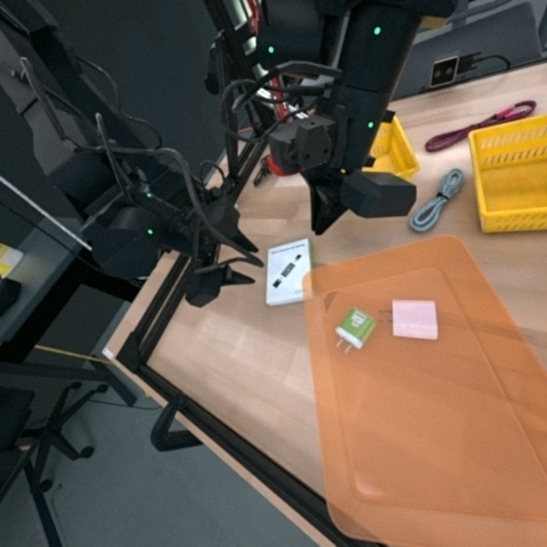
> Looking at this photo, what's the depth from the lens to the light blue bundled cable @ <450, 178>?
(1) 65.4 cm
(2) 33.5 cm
(2)
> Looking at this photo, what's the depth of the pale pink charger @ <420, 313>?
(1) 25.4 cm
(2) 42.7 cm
(1)
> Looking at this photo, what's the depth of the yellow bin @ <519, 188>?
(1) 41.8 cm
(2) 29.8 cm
(2)
